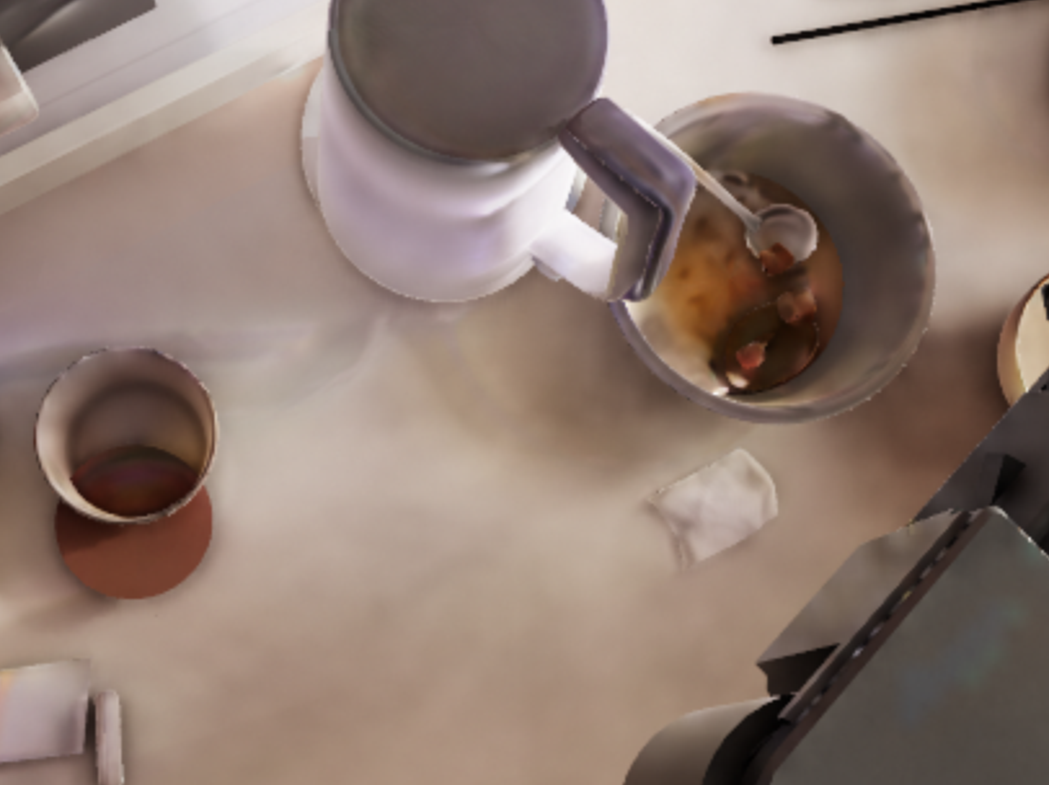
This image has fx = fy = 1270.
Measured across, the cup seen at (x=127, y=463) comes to 9.8 centimetres.
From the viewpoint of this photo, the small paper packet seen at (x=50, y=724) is 76.6 centimetres away.
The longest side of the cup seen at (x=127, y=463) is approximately 15.4 centimetres.
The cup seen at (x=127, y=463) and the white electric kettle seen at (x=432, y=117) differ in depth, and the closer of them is the white electric kettle.
